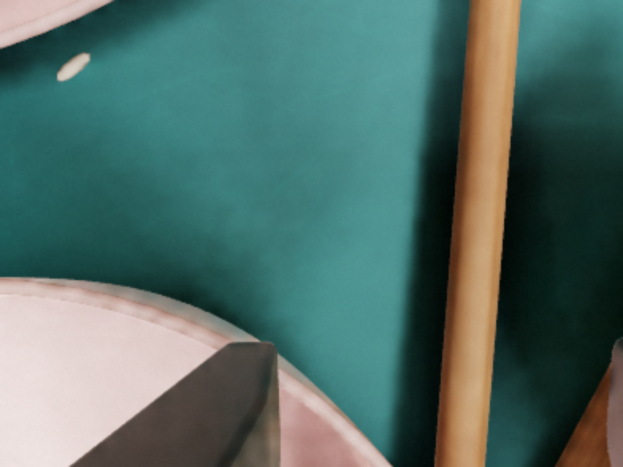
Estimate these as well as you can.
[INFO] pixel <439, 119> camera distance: 19.1 centimetres
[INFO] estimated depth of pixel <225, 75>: 19.1 centimetres
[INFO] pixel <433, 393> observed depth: 19.9 centimetres
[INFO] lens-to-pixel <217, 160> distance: 19.3 centimetres
